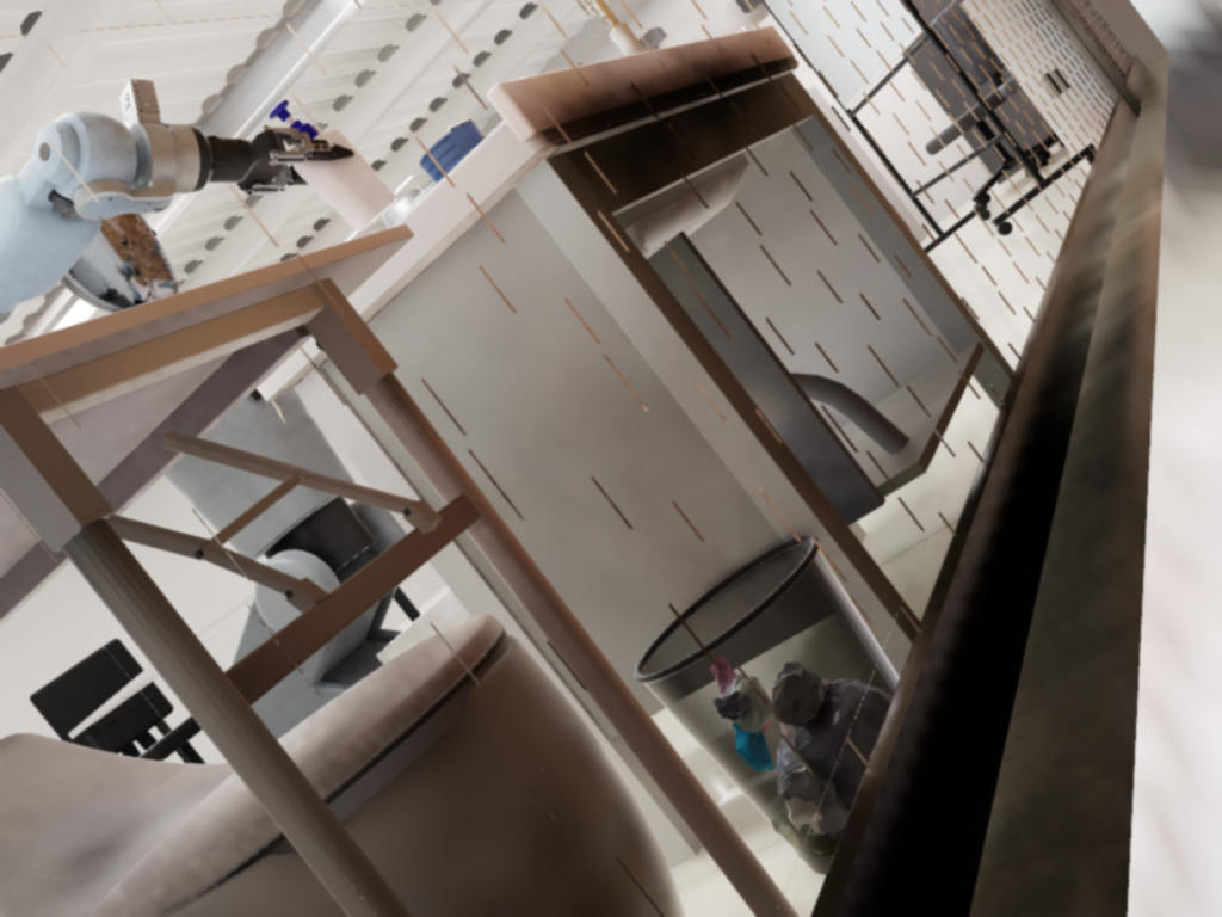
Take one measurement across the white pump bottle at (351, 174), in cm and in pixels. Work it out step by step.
Actual span: about 7.2 cm
Opposite edges: (325, 200), (366, 160)
Span in the image = sqrt((366 - 325)^2 + (200 - 160)^2) = 57 px
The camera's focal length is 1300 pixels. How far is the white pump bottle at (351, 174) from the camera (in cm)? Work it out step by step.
Distance = focal length * actual span / span in the image = 1300 * 7.2 / 57 = 164.2 cm
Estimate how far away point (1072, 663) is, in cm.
132.5
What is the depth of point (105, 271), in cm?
197.9
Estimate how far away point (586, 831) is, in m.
1.031
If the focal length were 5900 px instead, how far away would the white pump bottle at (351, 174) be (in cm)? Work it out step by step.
Distance = focal length * actual span / span in the image = 5900 * 7.2 / 57 = 745.3 cm
